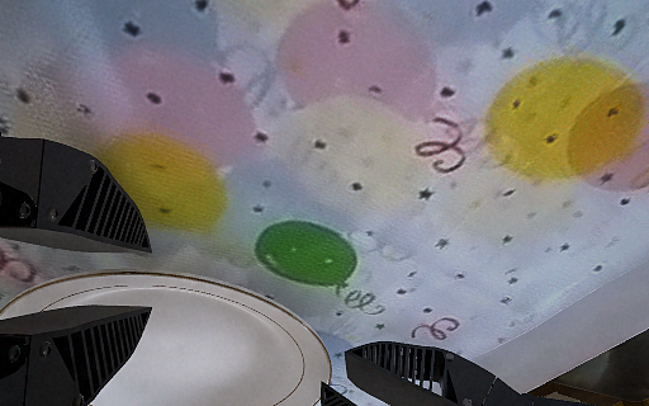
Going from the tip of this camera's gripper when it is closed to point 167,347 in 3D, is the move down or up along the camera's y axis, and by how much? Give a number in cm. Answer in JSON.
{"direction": "down", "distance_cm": 4.3}

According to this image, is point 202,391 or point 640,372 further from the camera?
point 640,372

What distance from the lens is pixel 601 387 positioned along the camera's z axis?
0.962 metres

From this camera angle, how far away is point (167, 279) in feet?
0.621

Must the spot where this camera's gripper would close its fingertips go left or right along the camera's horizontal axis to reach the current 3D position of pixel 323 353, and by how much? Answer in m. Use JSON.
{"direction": "right", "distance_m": 0.074}

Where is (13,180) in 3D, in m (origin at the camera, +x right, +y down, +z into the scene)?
(-0.070, -0.005, 0.113)

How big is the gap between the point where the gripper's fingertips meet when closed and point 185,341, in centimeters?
7.6

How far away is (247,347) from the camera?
0.249 m

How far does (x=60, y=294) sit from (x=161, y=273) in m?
0.046

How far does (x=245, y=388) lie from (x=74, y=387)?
0.152 meters

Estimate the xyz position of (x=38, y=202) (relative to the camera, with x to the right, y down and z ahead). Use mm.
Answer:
(-69, 0, 122)

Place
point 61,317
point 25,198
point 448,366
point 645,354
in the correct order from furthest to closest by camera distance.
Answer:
point 645,354
point 448,366
point 61,317
point 25,198

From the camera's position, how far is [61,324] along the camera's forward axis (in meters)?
0.137

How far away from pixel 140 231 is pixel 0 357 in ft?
0.205

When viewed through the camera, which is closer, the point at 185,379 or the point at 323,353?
the point at 323,353

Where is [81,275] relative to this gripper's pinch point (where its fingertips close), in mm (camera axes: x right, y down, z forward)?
(-14, 0, 5)

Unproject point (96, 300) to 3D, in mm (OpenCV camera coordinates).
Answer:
(-97, 41, 217)

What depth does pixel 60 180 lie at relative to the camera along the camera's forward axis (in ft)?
0.426

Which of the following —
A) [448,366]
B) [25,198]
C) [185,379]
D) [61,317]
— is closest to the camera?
[25,198]

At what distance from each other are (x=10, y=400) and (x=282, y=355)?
0.488 ft

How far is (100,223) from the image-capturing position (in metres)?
0.150

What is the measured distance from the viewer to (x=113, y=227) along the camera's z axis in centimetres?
15.7

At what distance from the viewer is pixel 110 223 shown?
15.4cm

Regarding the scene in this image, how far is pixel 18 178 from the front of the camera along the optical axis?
0.377ft

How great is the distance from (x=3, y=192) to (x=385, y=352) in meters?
0.166

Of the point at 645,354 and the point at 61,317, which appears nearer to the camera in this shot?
the point at 61,317
